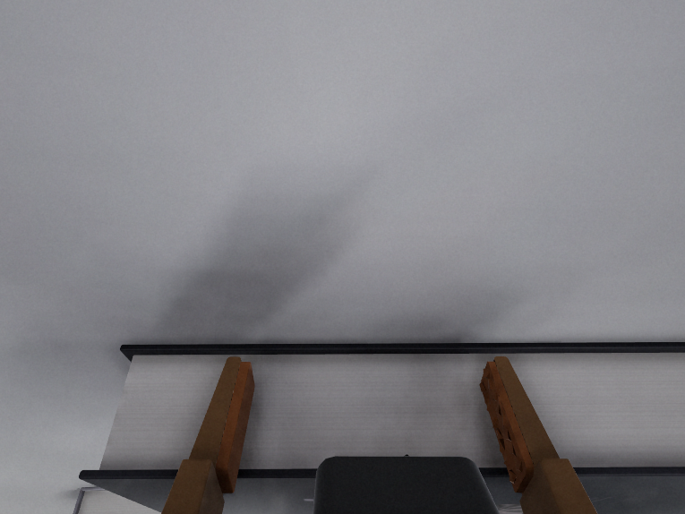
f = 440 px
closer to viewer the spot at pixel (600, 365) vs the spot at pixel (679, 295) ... the spot at pixel (679, 295)
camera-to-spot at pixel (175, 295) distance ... 130 millimetres
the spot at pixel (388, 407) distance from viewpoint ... 146 millimetres
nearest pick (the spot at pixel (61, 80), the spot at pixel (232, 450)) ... the spot at pixel (61, 80)
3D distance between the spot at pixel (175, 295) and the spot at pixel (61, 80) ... 70 millimetres
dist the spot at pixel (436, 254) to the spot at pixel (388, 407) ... 60 millimetres
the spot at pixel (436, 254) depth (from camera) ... 115 millimetres
